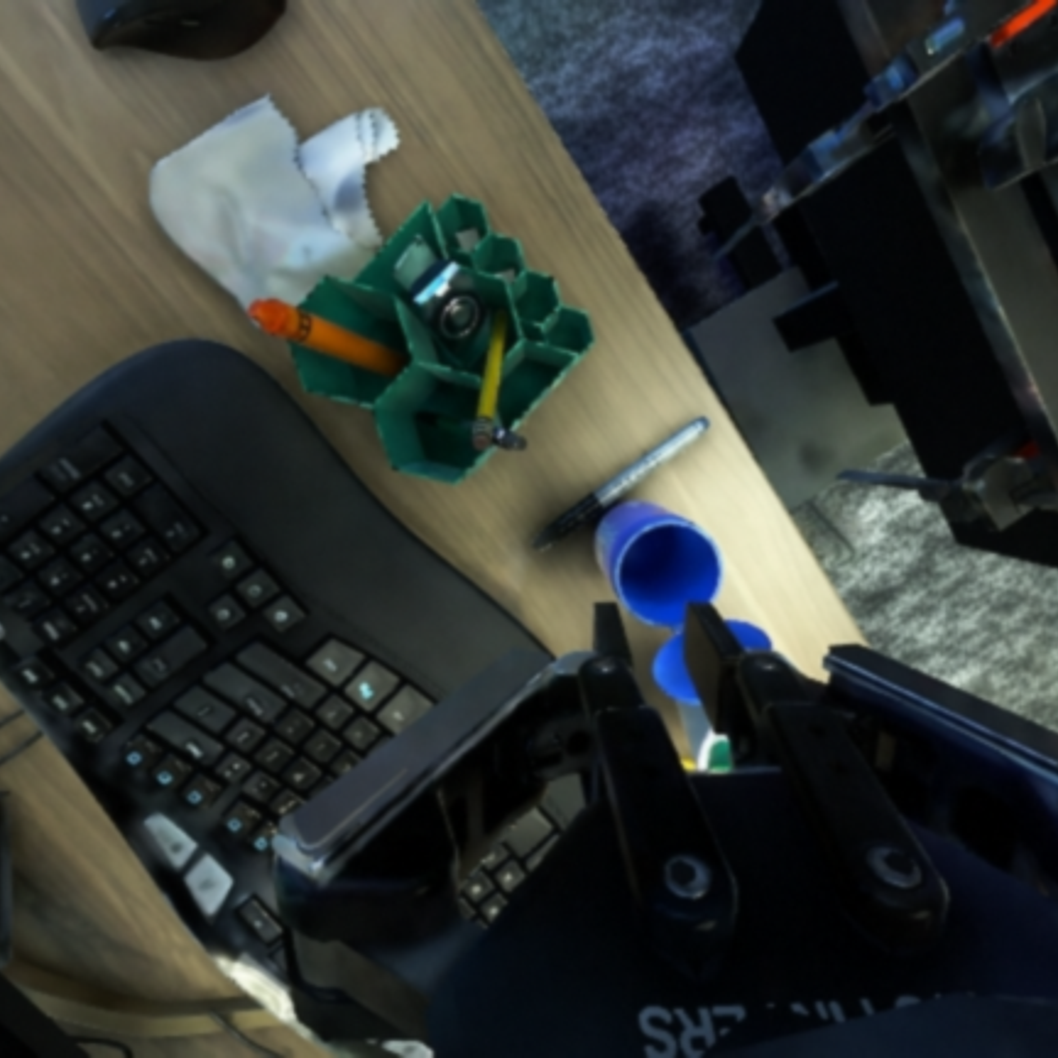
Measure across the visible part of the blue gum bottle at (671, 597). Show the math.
Actual span ≈ 4.9 cm
Edges: (634, 616), (722, 574)
Apparent span = √((722 - 634)² + (616 - 574)²) = 98 px
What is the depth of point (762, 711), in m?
0.105
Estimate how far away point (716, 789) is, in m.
0.091
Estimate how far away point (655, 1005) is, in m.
0.059
